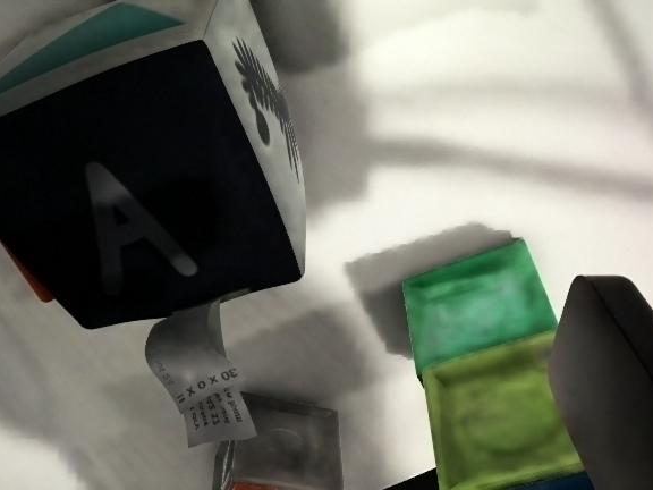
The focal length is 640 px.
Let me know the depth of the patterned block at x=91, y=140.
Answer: 6.1 inches.
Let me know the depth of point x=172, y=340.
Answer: 6.9 inches.
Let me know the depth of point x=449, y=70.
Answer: 9.1 inches.
